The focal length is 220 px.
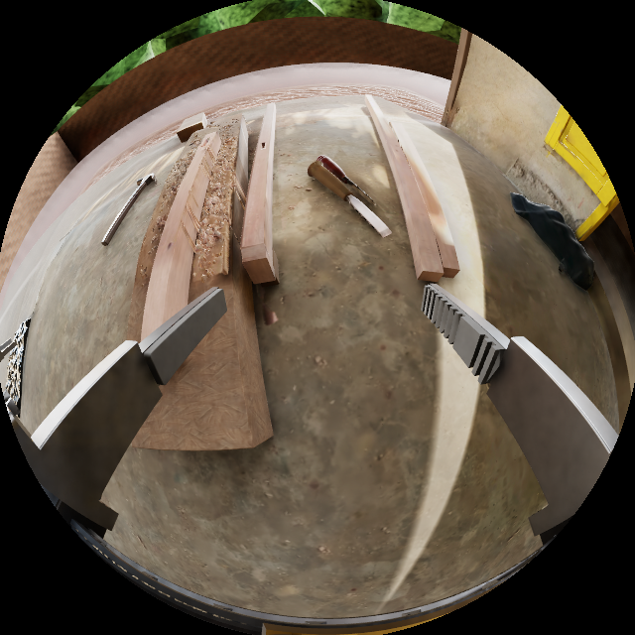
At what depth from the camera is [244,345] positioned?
0.23m

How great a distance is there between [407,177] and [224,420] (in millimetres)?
517

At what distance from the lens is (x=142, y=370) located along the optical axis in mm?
47

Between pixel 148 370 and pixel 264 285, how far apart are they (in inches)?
11.01

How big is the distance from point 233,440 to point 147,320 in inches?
5.55

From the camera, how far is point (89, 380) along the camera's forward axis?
3.0cm

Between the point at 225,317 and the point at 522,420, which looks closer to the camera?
the point at 522,420

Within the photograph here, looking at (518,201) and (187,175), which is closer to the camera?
(187,175)

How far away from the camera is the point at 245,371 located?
0.698 feet

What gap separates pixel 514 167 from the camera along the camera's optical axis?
419 mm

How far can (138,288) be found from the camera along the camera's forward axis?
0.781 feet

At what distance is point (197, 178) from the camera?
26.6 centimetres

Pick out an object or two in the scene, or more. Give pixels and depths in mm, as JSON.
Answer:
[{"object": "light wooden board", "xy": [418, 213], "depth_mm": 336}, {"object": "chisel", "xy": [341, 177], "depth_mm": 399}, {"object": "black cloth", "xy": [553, 234], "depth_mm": 318}, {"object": "long light wooden beam", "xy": [257, 268], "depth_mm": 262}]

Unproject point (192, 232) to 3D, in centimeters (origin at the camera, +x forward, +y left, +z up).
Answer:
(25.3, 16.7, 11.4)

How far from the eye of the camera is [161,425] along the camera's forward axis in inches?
6.96

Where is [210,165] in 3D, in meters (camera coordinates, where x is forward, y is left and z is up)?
(0.318, 0.201, 0.287)

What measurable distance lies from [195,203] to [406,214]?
35.2 centimetres

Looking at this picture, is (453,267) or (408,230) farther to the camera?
(408,230)
